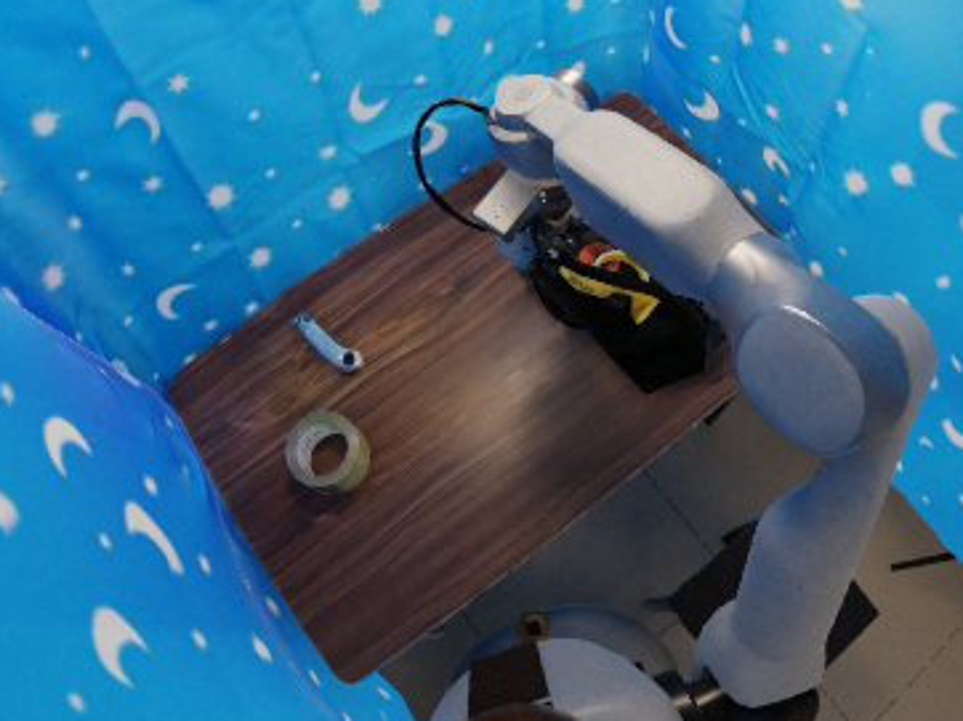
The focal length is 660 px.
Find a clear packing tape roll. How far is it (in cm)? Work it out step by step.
Position in the image: (299, 458)
Edges: (295, 423), (356, 484)
Size in the image = √((356 - 295)² + (484 - 423)²) = 86 px
Physical size ≈ 12.9 cm
Distance from the camera = focal length × physical size / size in the image = 660 × 12.9 / 86 = 99.0 cm
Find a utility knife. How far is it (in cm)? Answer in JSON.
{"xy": [323, 344], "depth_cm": 102.4}
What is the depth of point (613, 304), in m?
0.935
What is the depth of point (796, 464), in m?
1.736
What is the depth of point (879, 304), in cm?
38.3
